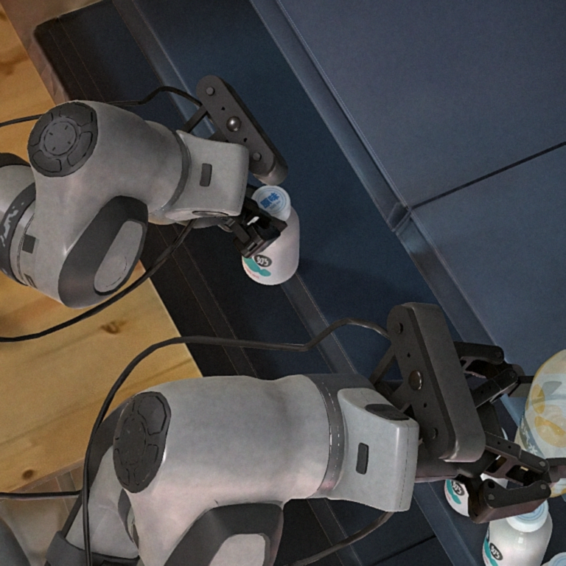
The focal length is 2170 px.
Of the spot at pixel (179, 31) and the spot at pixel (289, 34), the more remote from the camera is the spot at pixel (179, 31).
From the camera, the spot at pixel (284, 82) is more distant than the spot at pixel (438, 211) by 1.8 ft.
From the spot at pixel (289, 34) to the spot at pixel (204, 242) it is 2.8 ft.
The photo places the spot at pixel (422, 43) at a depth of 6.4 ft.
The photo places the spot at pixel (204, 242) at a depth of 9.1 ft.
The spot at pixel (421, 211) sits 6.1 ft from the camera.
